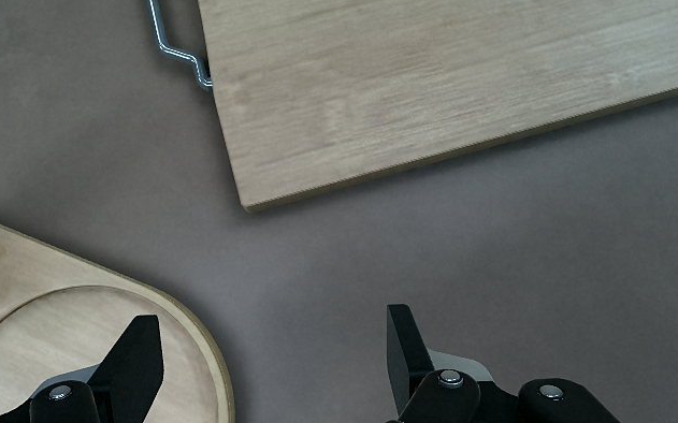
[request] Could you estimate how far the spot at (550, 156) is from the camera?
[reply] 269 millimeters
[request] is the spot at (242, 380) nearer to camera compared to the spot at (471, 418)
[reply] nope
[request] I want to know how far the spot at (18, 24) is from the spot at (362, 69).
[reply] 187 millimeters
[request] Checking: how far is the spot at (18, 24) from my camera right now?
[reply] 276 millimeters
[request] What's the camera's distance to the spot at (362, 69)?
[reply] 256 millimeters
